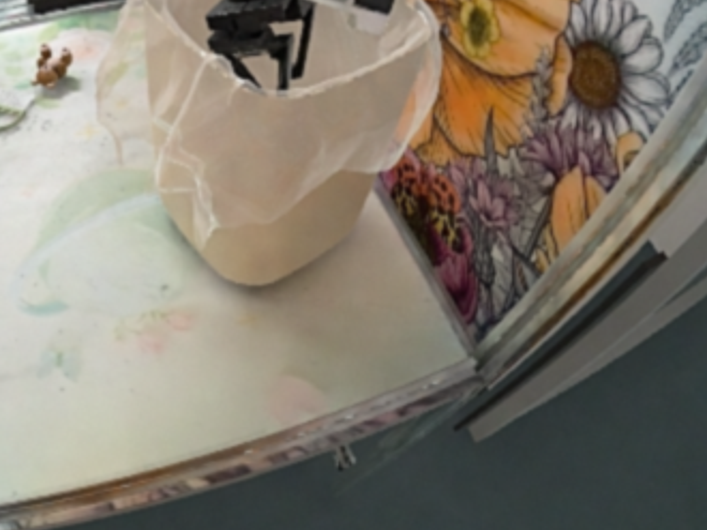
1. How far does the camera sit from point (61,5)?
Around 76.4cm
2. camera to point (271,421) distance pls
Around 51.2cm
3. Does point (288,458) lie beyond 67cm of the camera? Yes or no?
No
